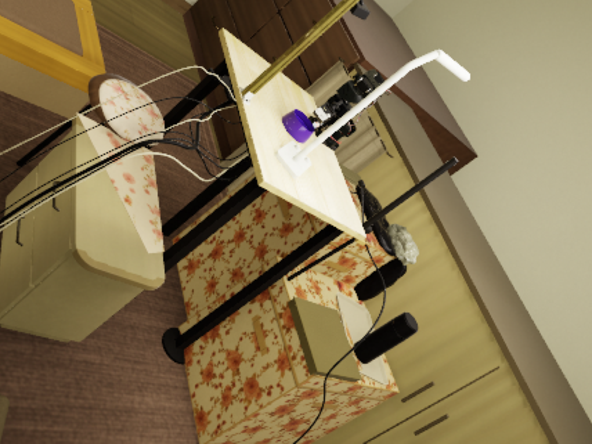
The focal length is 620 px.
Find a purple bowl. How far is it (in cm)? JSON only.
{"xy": [295, 118], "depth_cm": 163.0}
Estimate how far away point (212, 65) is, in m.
3.17
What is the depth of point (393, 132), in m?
2.26
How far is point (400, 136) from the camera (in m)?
2.30
